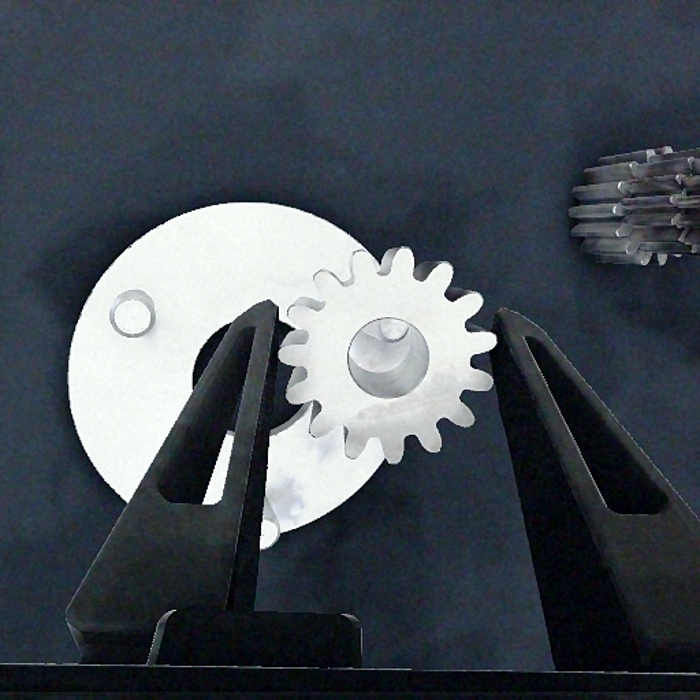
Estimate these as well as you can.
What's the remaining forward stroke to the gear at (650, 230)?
about 0.120 metres

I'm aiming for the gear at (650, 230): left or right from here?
right

